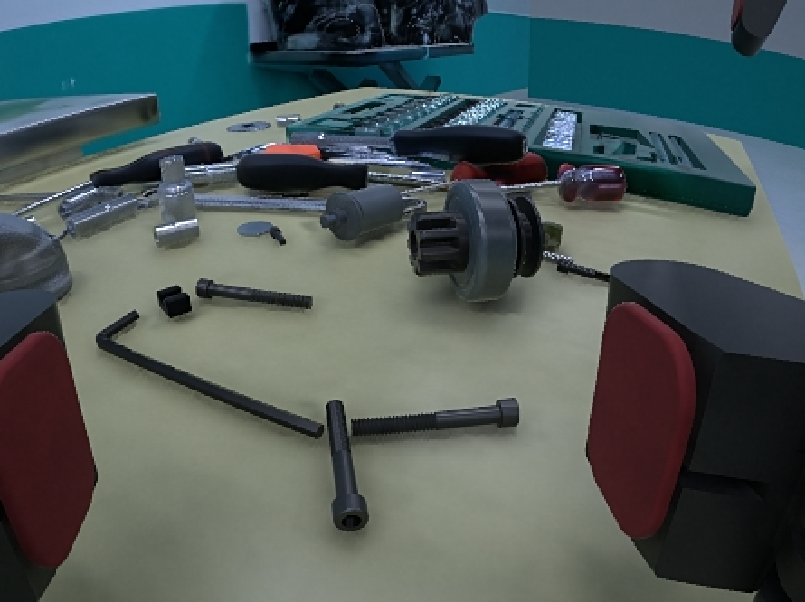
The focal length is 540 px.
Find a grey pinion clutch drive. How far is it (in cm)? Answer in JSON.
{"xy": [462, 241], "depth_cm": 20.2}
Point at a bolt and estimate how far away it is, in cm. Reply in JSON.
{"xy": [342, 512], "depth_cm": 11.9}
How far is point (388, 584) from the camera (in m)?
0.11
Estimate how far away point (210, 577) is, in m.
0.11
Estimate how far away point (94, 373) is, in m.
0.19
